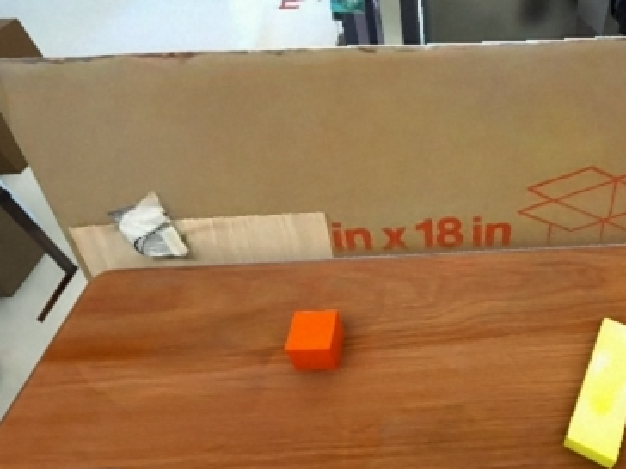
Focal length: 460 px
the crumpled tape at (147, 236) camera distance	0.452 m
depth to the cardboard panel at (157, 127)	0.400 m
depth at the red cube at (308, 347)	0.320 m
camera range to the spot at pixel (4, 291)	1.565 m
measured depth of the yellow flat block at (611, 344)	0.272 m
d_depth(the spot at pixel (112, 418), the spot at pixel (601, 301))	0.053 m
